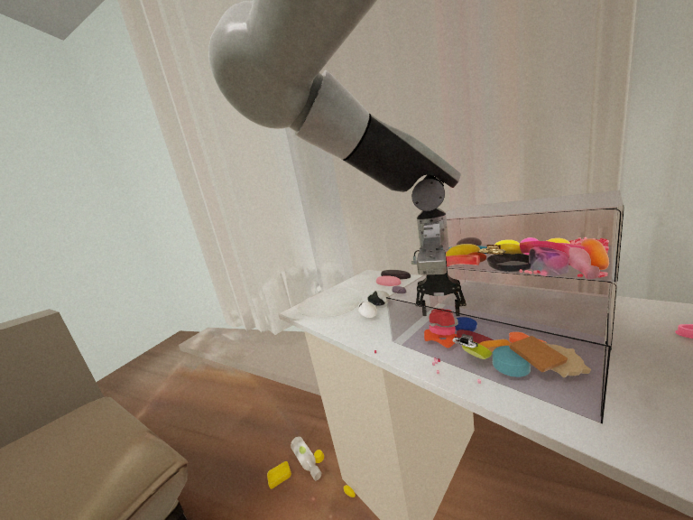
The yellow diamond-shaped block at pixel (276, 474) is further than point (594, 274) by how much? Use metres. Tell me briefly.
=> Depth difference is 0.531 m.
What's the range from the camera to the small clear bottle at pixel (297, 443)? Use metres. Tell me briefly.
=> Its depth is about 0.981 m.
Quick sanity check: point (262, 47) more than 0.13 m out from the camera? Yes or no?
=> Yes.
Is the separation between point (255, 2) and the camera under 0.1 m? Yes or no?
=> No.
What depth would a depth sensor at the camera report for point (270, 13)? Use metres. Tell me briefly.
=> 0.216 m.
Say whether point (452, 175) is located less than 0.6 m from the camera that shot this. Yes or no?
=> Yes.
